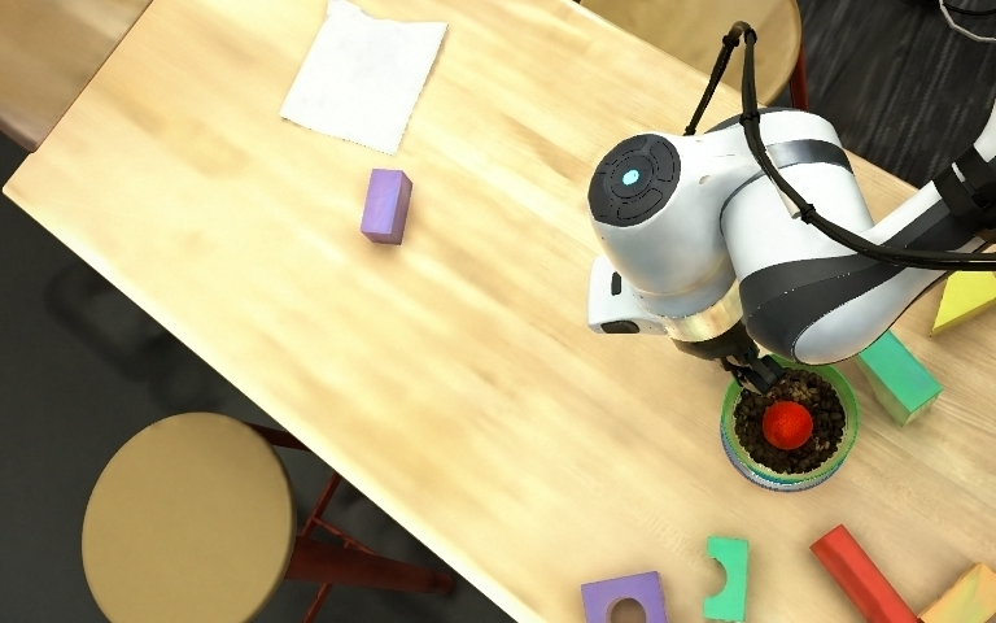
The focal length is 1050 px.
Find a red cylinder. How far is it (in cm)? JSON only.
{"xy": [883, 601], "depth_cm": 94.3}
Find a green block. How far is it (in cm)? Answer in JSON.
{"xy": [891, 373], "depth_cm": 96.0}
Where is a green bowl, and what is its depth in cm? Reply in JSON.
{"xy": [842, 393], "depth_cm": 96.7}
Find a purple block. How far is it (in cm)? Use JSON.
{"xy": [599, 609], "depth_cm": 100.2}
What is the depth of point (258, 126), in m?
1.297
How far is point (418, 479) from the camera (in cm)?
112.1
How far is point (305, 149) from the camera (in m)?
1.271
